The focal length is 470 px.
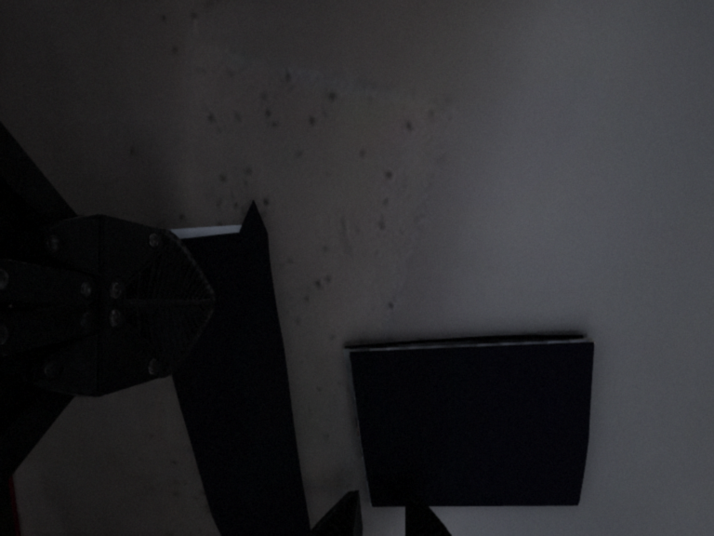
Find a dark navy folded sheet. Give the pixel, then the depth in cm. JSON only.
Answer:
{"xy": [451, 437], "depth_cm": 22.3}

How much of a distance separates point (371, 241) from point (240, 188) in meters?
0.06

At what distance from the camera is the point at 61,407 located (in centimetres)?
11.4

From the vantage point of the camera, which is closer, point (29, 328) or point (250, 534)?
point (29, 328)

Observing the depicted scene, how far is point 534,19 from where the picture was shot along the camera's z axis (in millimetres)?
165

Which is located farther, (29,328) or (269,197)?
(269,197)

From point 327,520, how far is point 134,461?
4.69 inches

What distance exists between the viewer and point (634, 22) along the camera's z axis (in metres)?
0.16

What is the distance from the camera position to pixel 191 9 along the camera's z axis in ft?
0.57

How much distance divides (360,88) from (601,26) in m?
0.09

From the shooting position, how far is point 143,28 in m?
0.18

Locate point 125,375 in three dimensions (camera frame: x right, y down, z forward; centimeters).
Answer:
(-6.4, 3.0, 13.2)

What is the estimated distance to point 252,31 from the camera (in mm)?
175

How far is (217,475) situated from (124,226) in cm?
17.5

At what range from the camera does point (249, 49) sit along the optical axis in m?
0.18

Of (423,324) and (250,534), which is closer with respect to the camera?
(423,324)

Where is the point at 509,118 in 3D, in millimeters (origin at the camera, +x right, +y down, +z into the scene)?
(57, -56, 177)

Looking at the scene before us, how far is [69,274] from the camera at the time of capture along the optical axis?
11.1 centimetres
